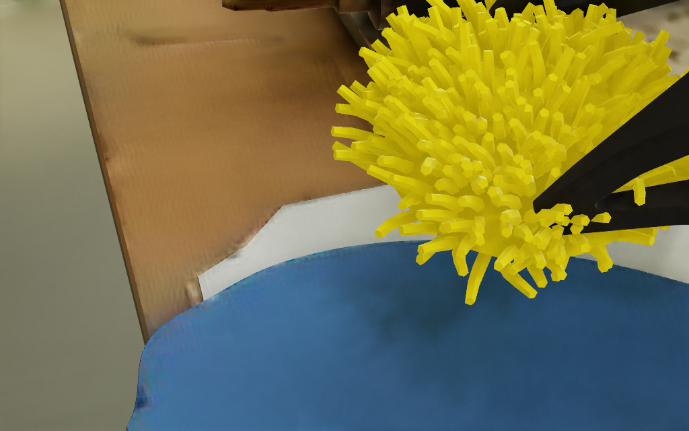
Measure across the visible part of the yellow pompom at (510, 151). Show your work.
Real span ≈ 7.1 cm
Opposite edges: (510, 21), (510, 282)
Span in the image = 282 − 21 = 261 px
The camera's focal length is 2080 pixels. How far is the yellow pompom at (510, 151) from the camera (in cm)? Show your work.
Distance = focal length × real span / span in the image = 2080 × 7.1 / 261 = 56.6 cm
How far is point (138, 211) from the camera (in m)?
0.621
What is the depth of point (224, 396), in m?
0.575
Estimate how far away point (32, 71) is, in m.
1.066
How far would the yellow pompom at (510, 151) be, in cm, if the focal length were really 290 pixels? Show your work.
Distance = focal length × real span / span in the image = 290 × 7.1 / 261 = 7.9 cm
